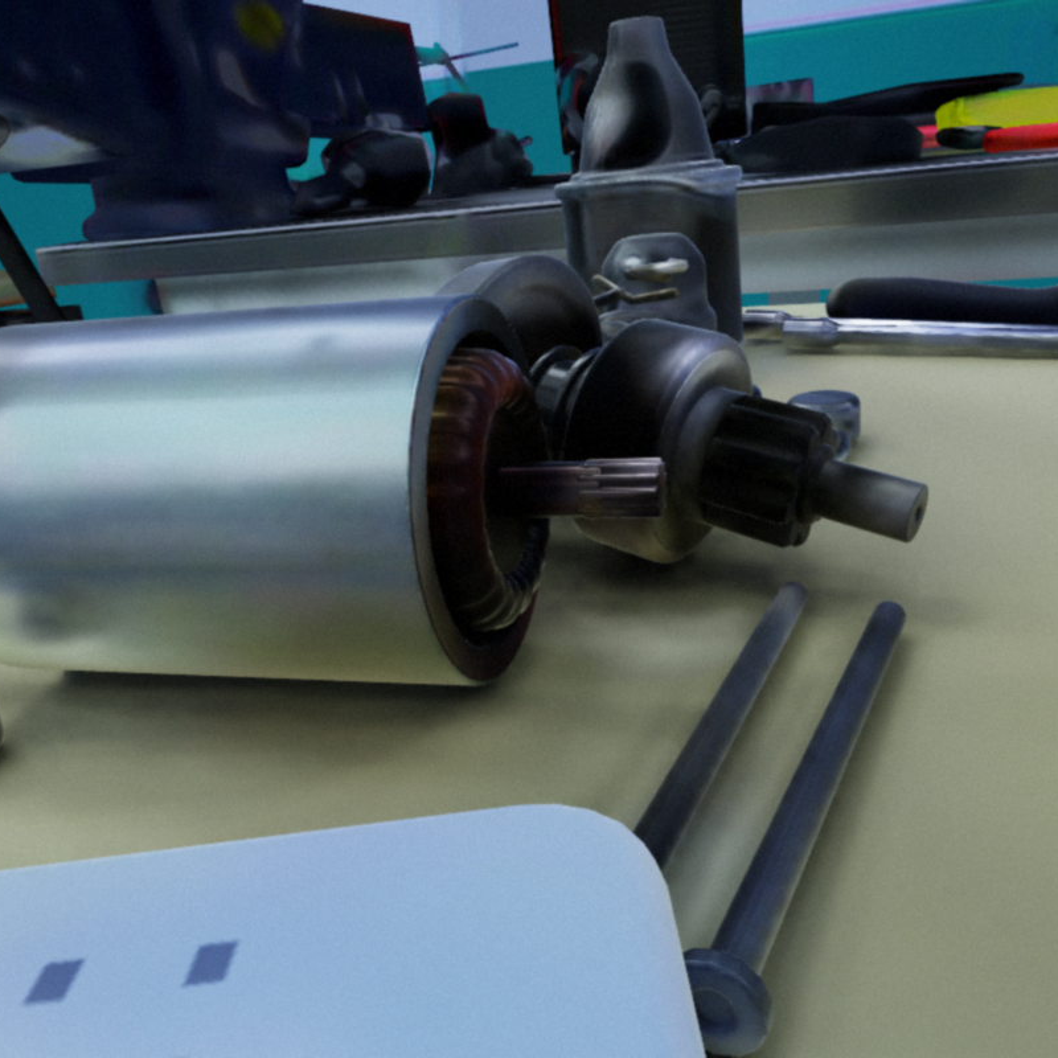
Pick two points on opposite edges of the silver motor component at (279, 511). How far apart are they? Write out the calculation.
Real size ≈ 5.9 cm
Endpoints: (273, 678), (287, 305)
Apparent size = √((287 − 273)² + (678 − 305)²) = 373 px
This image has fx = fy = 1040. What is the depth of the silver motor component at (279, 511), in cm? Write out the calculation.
Distance = focal length × real size / apparent size = 1040 × 5.9 / 373 = 16.5 cm
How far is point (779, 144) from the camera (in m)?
0.63
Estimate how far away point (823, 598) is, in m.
0.20
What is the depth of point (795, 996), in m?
0.11
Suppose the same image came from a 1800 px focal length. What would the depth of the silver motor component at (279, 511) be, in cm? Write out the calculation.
Distance = focal length × real size / apparent size = 1800 × 5.9 / 373 = 28.5 cm
